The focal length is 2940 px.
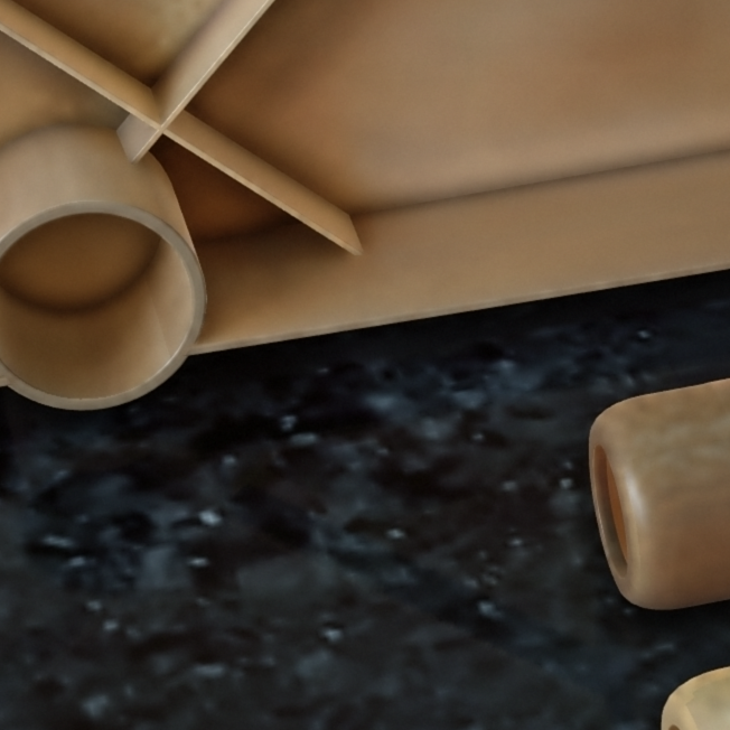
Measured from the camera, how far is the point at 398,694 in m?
0.489

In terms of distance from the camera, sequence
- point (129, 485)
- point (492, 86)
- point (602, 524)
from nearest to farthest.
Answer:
point (602, 524), point (129, 485), point (492, 86)

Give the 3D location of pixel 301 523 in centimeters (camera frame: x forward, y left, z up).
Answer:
(52.8, 1.1, -2.8)

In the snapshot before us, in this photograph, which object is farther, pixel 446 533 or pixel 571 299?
pixel 571 299

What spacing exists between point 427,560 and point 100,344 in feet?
0.294

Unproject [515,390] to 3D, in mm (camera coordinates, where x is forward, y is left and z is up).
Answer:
(555, -28, -5)

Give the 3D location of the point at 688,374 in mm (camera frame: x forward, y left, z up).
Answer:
(555, -61, -2)

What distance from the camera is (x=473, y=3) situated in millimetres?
568

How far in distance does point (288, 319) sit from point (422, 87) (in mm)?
56

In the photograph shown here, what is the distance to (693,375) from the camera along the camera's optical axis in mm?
555

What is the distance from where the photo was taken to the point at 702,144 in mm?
593

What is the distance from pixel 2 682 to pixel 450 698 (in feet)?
0.251

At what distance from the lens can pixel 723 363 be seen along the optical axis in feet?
1.827

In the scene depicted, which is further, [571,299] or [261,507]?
[571,299]

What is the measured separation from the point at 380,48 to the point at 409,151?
2.3cm

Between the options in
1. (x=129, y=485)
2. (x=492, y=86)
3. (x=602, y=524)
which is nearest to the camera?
(x=602, y=524)

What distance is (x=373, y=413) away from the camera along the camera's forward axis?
552 mm

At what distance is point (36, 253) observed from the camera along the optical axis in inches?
22.57

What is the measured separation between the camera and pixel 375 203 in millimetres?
584

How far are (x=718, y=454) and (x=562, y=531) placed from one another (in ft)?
0.160

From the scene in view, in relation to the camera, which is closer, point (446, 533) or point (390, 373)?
point (446, 533)

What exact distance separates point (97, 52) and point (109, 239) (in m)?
0.039

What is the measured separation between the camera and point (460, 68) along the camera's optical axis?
22.59 inches
